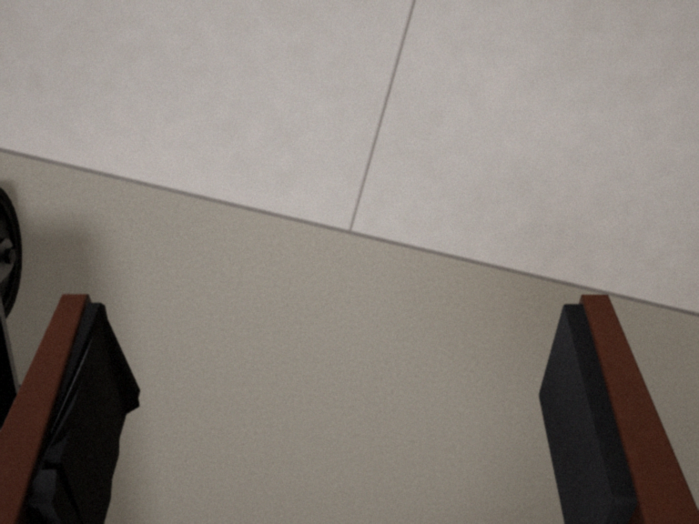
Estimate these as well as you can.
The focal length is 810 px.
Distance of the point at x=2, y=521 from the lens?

Roughly 10.3 centimeters

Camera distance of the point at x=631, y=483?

Roughly 10.7 centimeters

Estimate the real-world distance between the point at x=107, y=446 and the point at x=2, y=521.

Roughly 3.1 centimeters

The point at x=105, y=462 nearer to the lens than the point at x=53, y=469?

No

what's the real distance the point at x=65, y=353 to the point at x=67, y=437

Roughly 1.4 centimeters

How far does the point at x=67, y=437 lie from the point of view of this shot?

Roughly 11.3 centimeters

